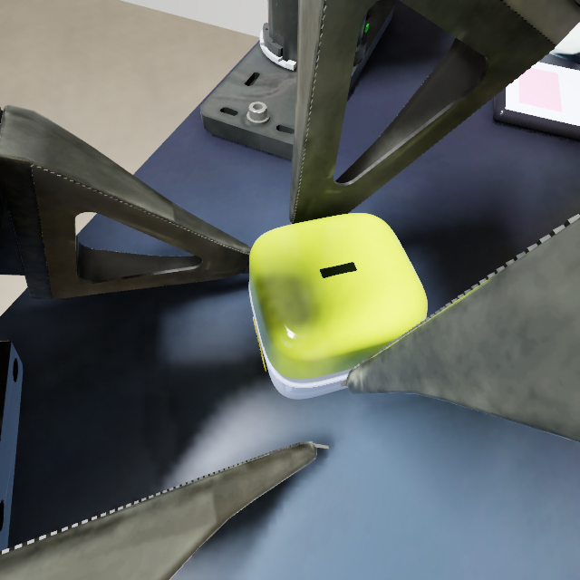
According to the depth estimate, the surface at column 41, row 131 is 75 mm from the camera.
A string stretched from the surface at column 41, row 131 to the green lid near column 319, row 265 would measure 74 mm.
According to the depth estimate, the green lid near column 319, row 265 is 83 mm from the camera.
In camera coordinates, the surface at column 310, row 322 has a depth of 75 mm.
